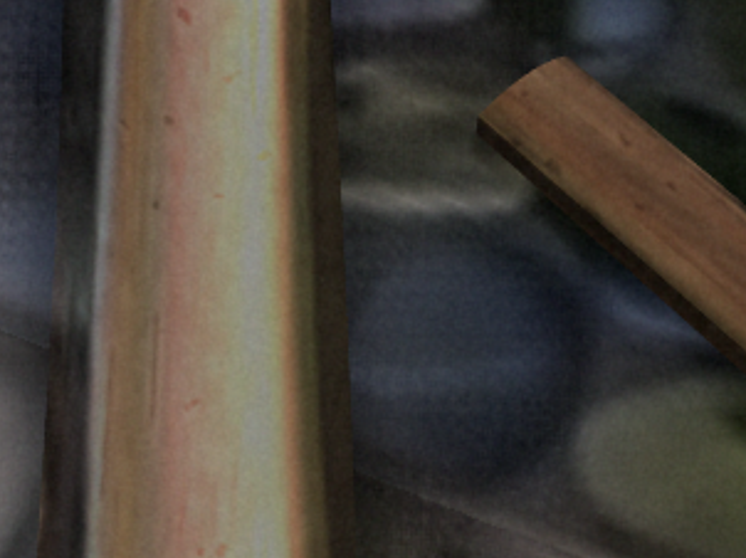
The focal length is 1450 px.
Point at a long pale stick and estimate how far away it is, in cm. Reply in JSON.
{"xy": [193, 104], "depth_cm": 21.2}
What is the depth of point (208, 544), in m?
0.184
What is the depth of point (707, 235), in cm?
20.1
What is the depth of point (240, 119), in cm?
21.1
